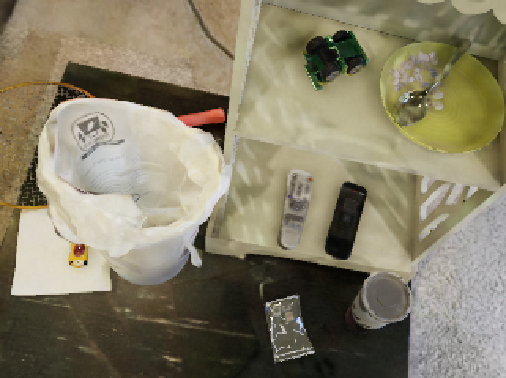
<question>Along the viewing direction, how far away is the silver utensil?
1: 73 centimeters 2: 126 centimeters</question>
<answer>1: 73 centimeters</answer>
<question>Along the viewing direction, how far away is the plastic cup?
1: 90 centimeters 2: 225 centimeters 3: 142 centimeters</question>
<answer>1: 90 centimeters</answer>
<question>Along the viewing direction, how far away is the white remote at [290, 229]?
1: 169 centimeters 2: 96 centimeters</question>
<answer>2: 96 centimeters</answer>
